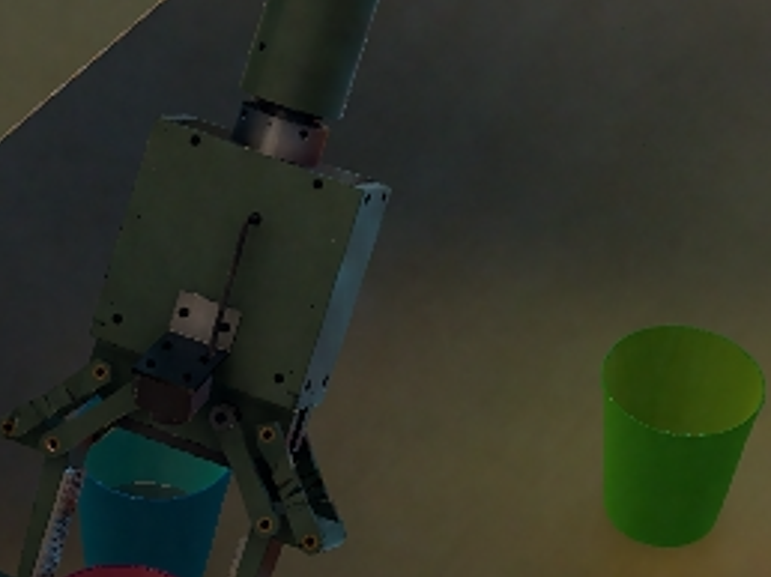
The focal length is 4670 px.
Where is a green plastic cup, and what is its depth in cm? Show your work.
Location: (682, 399)
Edge pixels: (682, 325), (682, 546)
Span in pixels = 546 - 325 = 221 px
Real span ≈ 10.4 cm
Distance from the camera = focal length * real span / span in pixels = 4670 * 10.4 / 221 = 219.8 cm
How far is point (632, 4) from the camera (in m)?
2.513
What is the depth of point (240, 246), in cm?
185.0
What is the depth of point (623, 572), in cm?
219.2
